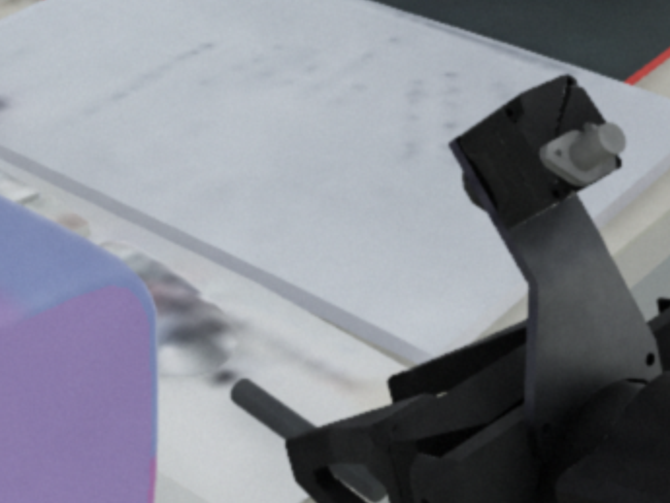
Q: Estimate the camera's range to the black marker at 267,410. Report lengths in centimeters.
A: Approx. 48.9 cm
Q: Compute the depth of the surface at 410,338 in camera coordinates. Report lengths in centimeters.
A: Approx. 52.6 cm
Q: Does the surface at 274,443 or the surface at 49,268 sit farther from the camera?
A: The surface at 274,443
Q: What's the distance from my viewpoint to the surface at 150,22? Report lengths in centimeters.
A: Approx. 72.2 cm
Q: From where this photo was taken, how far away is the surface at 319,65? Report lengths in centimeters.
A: Approx. 68.9 cm
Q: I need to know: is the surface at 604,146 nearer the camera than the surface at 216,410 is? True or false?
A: True
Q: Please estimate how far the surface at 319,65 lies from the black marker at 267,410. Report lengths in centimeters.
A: Approx. 24.1 cm
